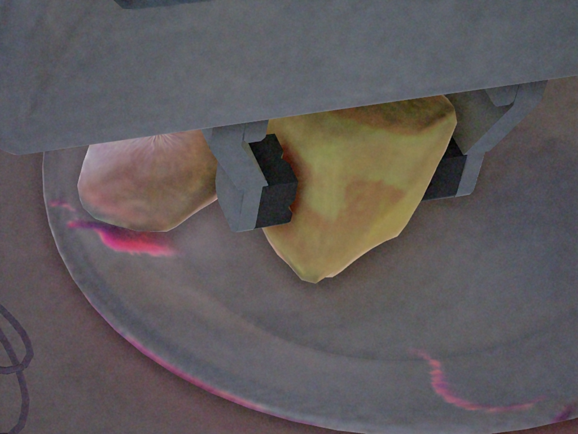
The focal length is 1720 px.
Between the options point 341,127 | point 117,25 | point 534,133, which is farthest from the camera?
point 534,133

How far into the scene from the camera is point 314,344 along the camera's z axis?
0.429 meters

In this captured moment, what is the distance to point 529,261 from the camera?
17.71 inches

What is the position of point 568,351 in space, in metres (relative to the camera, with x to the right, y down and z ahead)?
(0.067, 0.032, 0.415)

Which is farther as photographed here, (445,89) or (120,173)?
(120,173)

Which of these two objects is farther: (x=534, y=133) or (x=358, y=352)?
(x=534, y=133)

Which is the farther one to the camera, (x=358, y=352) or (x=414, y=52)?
(x=358, y=352)

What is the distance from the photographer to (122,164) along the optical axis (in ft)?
1.465

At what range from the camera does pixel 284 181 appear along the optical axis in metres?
0.421

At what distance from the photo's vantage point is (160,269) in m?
0.445

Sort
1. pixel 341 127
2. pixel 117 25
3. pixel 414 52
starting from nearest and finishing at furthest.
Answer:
pixel 117 25, pixel 414 52, pixel 341 127

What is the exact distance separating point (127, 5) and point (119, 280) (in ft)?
0.333

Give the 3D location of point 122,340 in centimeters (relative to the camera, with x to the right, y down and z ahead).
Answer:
(-4.2, 3.1, 43.8)

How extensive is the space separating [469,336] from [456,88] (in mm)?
66

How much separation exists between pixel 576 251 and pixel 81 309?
130 millimetres

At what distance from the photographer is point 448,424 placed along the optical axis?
0.391 m

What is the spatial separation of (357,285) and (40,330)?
82 mm

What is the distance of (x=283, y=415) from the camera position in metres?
0.396

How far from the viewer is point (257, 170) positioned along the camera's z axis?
41.3 cm

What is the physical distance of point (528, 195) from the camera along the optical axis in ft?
1.543

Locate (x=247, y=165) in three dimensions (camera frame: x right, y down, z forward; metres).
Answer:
(-0.010, -0.012, 0.409)

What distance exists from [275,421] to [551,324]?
7.5cm

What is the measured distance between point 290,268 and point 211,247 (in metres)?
0.023
